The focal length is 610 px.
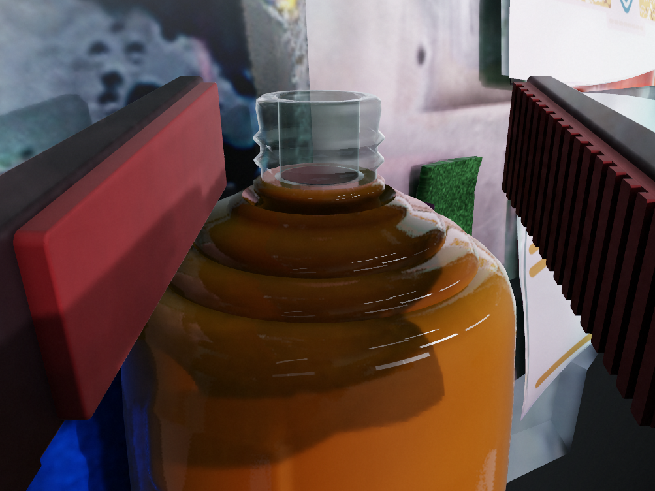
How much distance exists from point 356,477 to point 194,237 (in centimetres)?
4.7

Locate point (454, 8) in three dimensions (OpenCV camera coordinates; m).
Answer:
(0.057, -0.107, 0.272)

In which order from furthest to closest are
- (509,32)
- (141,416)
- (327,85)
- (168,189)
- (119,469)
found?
1. (509,32)
2. (327,85)
3. (119,469)
4. (141,416)
5. (168,189)

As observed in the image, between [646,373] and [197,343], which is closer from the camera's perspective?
[646,373]

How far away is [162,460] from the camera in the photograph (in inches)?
4.29

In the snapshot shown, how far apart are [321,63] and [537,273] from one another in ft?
0.617

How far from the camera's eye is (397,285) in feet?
0.344

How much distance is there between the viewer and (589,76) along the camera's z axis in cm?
30.9

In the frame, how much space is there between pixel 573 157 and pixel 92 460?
117mm

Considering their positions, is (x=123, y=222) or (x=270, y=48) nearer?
(x=123, y=222)

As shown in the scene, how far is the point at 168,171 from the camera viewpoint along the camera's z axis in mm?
88

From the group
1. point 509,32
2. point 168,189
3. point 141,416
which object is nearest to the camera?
point 168,189

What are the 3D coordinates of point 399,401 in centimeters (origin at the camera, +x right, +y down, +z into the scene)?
(1.2, 2.5, 9.9)

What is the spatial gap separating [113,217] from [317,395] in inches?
1.73

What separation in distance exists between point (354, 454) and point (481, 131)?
236 mm

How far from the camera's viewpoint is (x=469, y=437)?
0.109 m

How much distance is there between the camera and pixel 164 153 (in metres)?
0.086

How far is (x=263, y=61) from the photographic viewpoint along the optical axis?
190 mm

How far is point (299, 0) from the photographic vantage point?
0.195 metres

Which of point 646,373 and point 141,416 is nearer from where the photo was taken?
point 646,373

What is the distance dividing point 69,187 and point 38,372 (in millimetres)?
19

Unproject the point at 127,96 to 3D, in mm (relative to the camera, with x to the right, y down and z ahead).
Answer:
(-53, -40, 163)

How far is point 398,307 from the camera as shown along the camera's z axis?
4.06 inches
